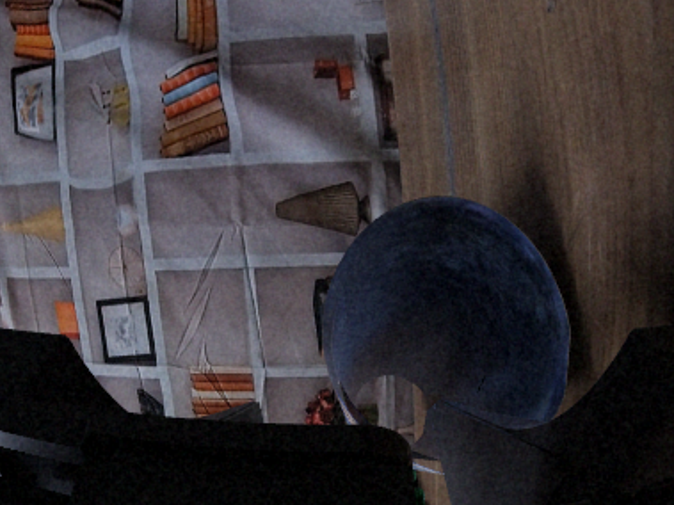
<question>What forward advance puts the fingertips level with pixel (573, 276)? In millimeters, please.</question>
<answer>52 mm.</answer>
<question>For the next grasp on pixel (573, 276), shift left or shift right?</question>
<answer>Right.</answer>
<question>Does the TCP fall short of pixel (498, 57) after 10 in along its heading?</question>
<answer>No.</answer>
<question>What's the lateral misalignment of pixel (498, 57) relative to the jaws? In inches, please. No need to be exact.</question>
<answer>Right by 3 in.</answer>
